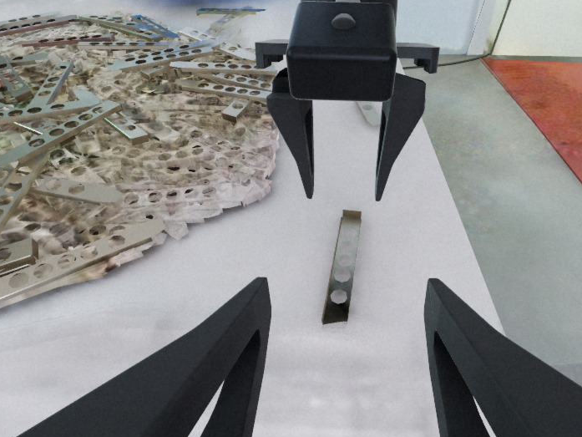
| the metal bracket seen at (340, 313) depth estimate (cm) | 27.2 |
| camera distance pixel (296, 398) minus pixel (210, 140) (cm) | -18.4 |
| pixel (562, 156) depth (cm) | 154.7 |
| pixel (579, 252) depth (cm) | 121.6 |
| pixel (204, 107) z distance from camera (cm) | 44.7 |
